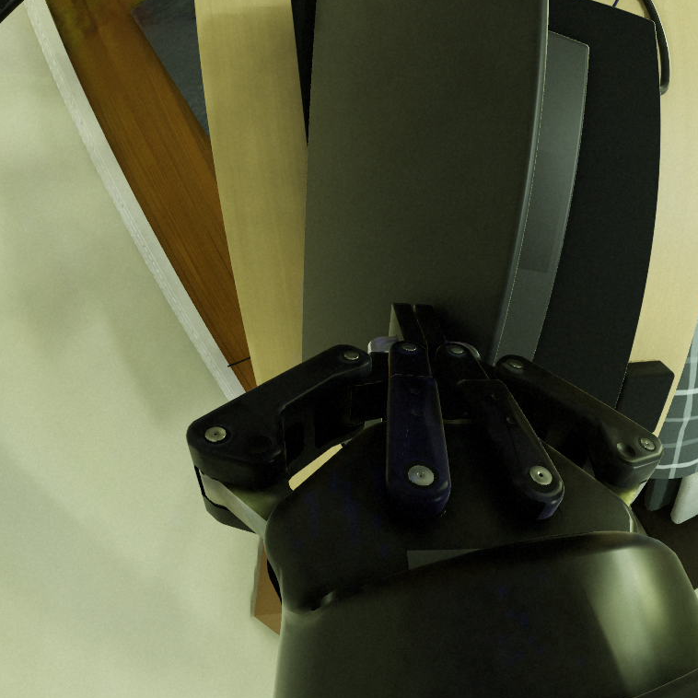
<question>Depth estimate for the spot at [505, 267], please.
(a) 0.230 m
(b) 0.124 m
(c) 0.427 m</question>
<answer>(b) 0.124 m</answer>
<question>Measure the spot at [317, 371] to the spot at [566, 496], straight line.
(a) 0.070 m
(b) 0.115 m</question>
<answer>(a) 0.070 m</answer>
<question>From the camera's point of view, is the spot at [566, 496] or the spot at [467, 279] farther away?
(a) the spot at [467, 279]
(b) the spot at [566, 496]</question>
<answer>(a) the spot at [467, 279]</answer>
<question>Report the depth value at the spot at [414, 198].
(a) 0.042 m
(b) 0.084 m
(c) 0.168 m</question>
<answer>(c) 0.168 m</answer>
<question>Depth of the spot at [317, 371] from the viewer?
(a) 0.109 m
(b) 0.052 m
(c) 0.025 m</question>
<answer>(a) 0.109 m</answer>
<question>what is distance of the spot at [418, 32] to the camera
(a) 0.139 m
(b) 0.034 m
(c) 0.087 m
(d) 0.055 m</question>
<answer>(a) 0.139 m</answer>
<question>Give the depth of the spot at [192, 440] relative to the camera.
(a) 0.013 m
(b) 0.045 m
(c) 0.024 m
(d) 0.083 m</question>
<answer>(d) 0.083 m</answer>
